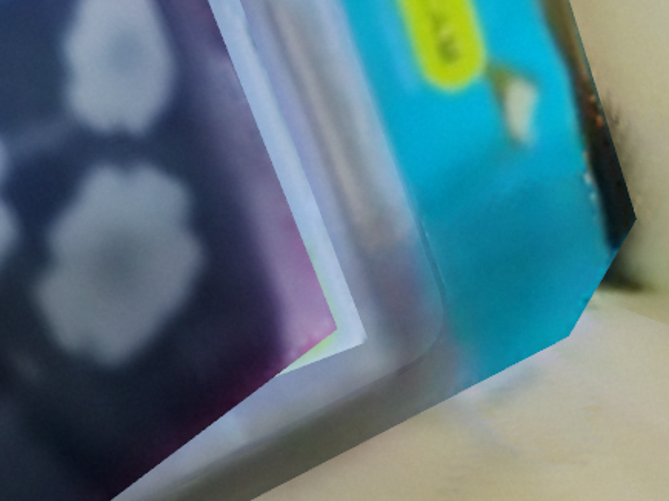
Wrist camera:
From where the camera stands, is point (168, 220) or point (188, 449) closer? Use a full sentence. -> Of point (168, 220) and point (188, 449), the lower depth value goes to point (168, 220).
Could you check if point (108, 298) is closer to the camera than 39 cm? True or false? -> true
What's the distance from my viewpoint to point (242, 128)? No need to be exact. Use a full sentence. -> The distance between the lens and point (242, 128) is 22 cm.
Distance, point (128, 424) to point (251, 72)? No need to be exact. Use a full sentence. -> Point (128, 424) and point (251, 72) sit about 6 cm from each other.
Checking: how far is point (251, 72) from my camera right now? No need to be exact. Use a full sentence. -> The distance from the camera to point (251, 72) is 24 cm.
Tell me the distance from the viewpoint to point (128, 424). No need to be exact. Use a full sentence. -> The scene depth at point (128, 424) is 22 cm.
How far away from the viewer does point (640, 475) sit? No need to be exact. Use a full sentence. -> Measured from the camera, point (640, 475) is 25 cm away.
